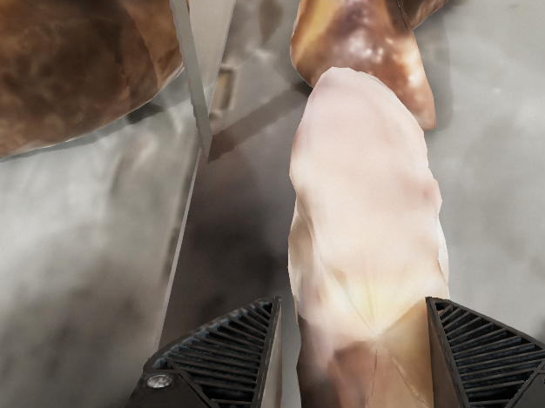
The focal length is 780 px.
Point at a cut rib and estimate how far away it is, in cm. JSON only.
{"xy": [380, 232], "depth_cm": 19.7}
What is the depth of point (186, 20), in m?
0.272
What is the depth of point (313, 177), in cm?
20.8
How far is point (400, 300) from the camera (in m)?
0.188
